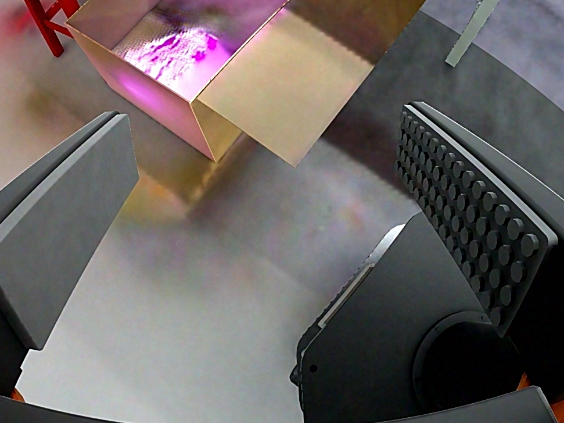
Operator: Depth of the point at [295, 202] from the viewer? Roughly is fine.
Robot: Approximately 1.00 m.
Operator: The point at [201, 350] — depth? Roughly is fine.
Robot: Approximately 0.91 m.
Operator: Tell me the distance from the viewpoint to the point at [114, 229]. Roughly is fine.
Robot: Approximately 0.98 m.
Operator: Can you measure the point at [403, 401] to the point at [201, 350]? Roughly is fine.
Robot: Approximately 0.57 m.
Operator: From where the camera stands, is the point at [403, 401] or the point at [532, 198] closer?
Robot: The point at [532, 198].
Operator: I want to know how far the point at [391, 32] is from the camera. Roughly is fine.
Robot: Approximately 0.74 m.
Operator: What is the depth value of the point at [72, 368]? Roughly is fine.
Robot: Approximately 0.88 m.
